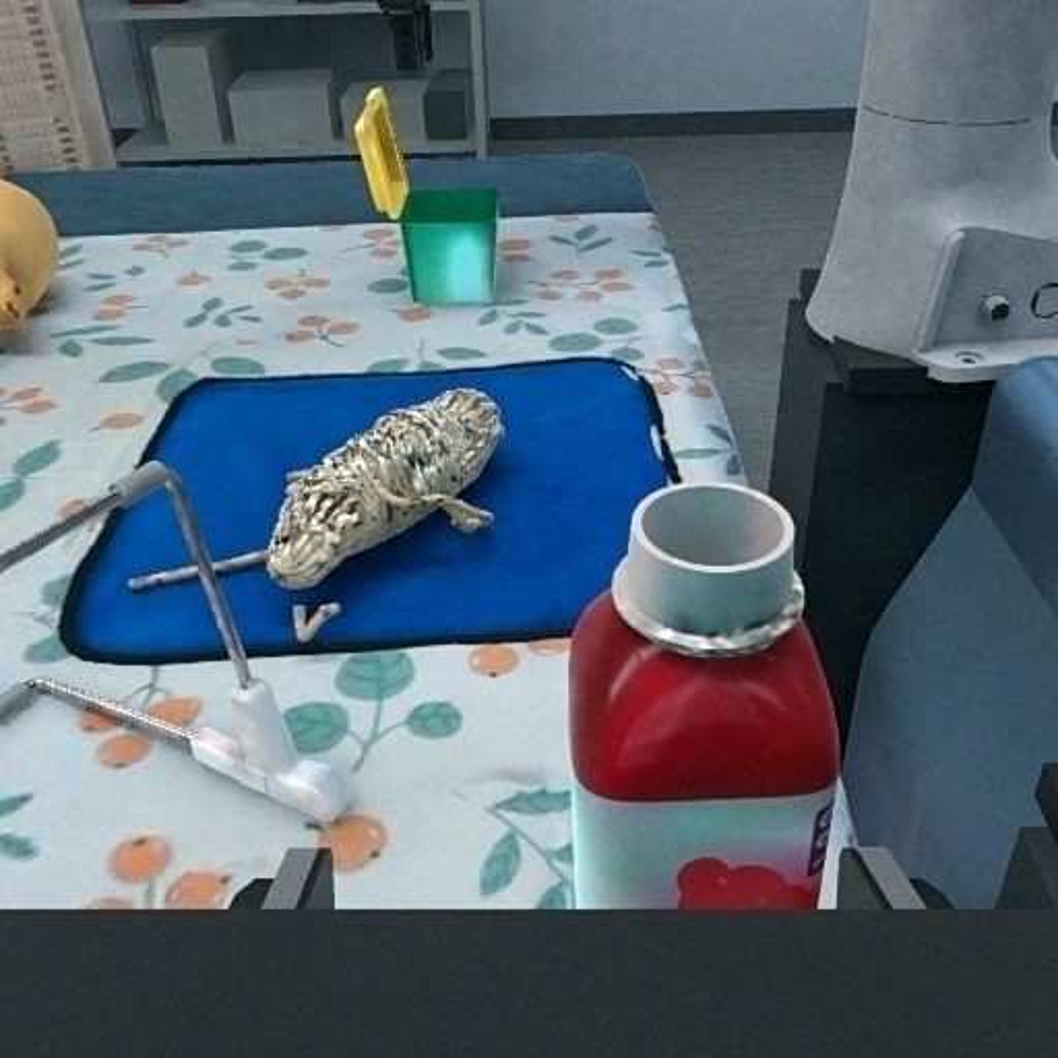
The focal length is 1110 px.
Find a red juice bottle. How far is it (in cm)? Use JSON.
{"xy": [649, 685], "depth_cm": 22.7}
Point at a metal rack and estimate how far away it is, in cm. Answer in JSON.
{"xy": [306, 782], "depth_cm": 39.6}
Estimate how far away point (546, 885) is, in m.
0.375
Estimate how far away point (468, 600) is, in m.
0.506
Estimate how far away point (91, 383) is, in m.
0.717
